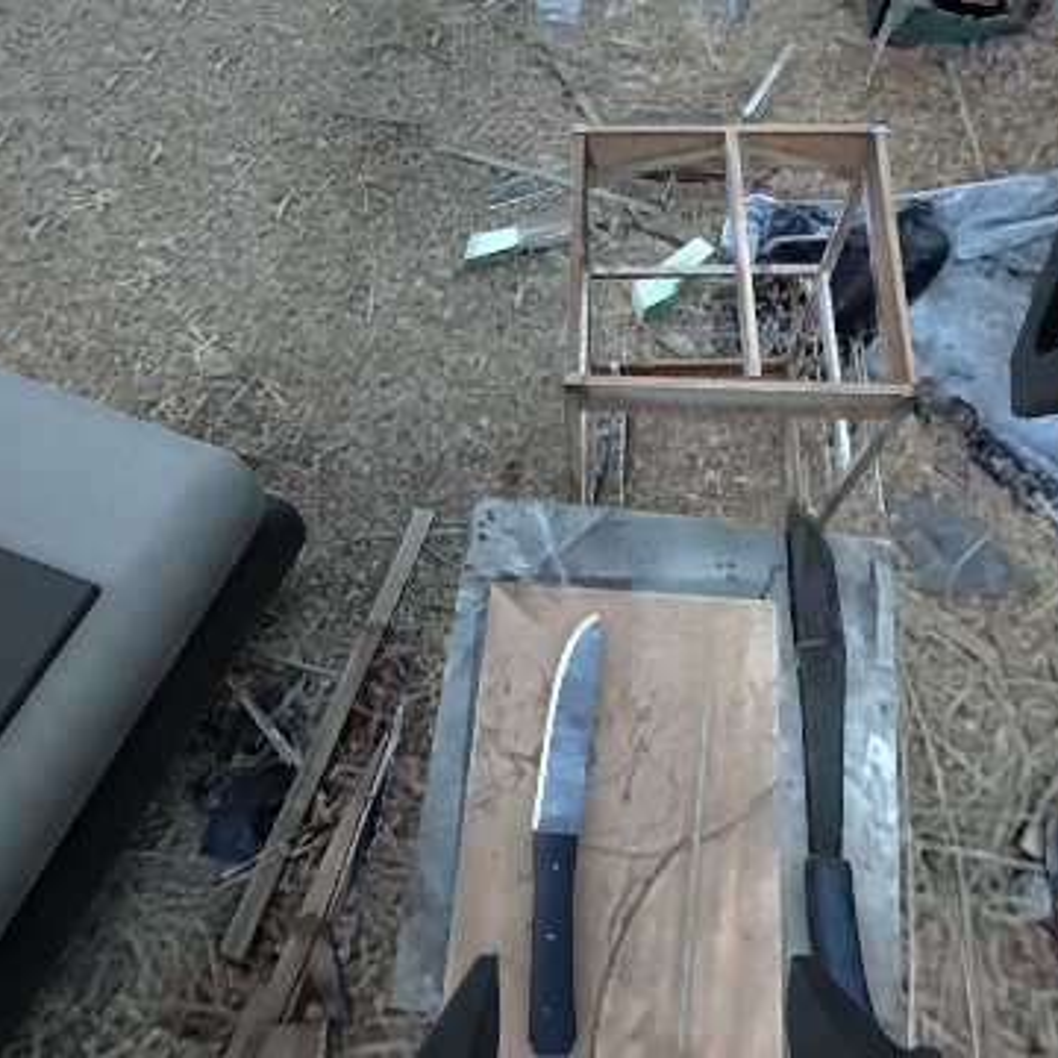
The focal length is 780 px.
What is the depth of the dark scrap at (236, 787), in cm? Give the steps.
Physical span: about 7.2 cm
Opposite edges: (205, 770), (278, 811)
Span in pixels = sqrt((278 - 205)^2 + (811 - 770)^2) = 84 px
Distance = focal length * physical span / span in pixels = 780 * 7.2 / 84 = 66.9 cm
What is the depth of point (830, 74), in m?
1.113
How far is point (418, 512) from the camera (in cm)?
77.8
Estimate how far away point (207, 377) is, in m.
0.846
